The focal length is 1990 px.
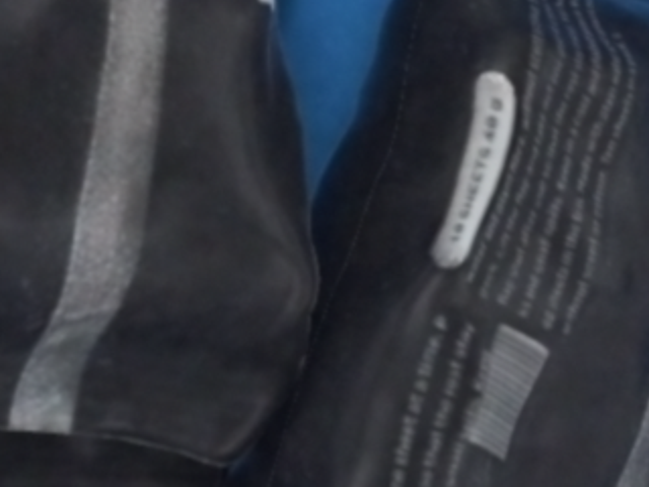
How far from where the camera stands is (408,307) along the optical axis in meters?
0.24

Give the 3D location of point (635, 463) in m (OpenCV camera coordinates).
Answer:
(0.041, 0.029, 0.262)

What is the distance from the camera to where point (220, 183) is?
0.761 feet

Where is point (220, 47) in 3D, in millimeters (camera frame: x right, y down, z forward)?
(-12, -23, 235)

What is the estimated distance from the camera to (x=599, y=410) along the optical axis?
25.5cm

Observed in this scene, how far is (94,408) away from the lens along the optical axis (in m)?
0.24

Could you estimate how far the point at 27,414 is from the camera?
237mm

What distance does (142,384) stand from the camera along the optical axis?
241 millimetres

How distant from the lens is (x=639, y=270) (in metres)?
0.26

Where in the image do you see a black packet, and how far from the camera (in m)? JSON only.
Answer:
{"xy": [603, 203], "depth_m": 0.255}

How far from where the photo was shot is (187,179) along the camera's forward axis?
23.0 centimetres
